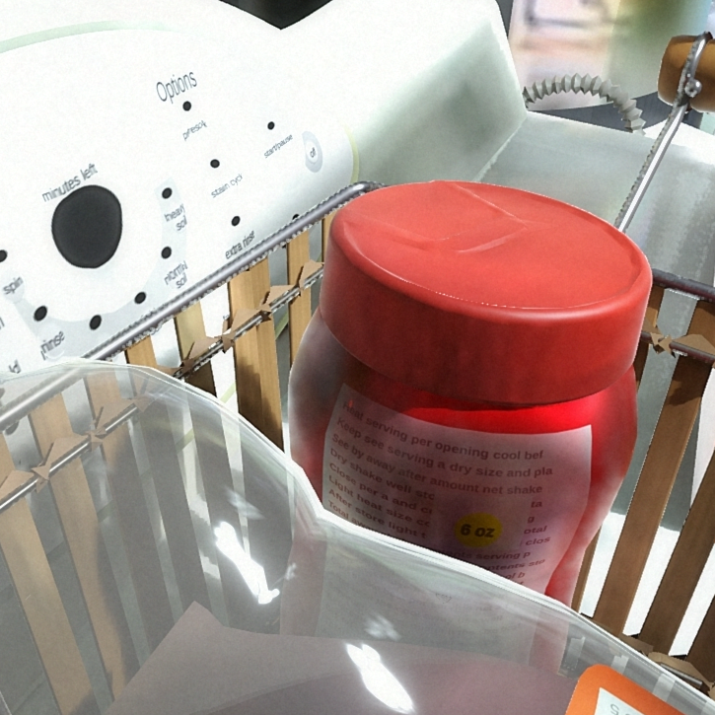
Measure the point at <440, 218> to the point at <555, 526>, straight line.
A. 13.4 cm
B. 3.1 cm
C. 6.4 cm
C
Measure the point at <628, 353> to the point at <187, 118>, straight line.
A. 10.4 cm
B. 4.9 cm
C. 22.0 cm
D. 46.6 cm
C
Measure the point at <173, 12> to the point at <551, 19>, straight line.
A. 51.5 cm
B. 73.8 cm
A
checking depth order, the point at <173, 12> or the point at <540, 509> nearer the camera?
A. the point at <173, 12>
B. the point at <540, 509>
B
